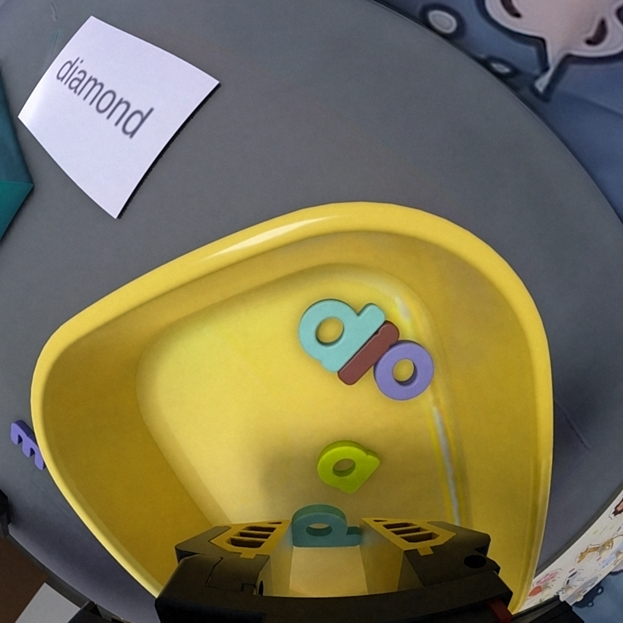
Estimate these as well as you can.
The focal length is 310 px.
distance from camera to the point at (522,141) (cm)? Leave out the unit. 10.7
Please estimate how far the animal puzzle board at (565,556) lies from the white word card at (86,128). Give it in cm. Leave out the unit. 45.5
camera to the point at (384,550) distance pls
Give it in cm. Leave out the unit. 7.7
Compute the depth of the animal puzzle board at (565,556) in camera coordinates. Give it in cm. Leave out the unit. 14.8
